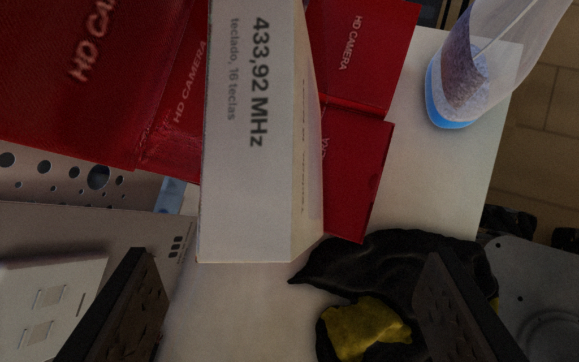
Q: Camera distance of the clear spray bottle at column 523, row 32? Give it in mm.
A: 215 millimetres
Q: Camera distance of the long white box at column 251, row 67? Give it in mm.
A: 120 millimetres
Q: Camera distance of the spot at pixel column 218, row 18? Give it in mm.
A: 124 millimetres
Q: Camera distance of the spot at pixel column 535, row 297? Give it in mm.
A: 765 millimetres
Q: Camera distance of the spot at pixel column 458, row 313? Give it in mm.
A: 71 millimetres
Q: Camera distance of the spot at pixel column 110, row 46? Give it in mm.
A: 111 millimetres
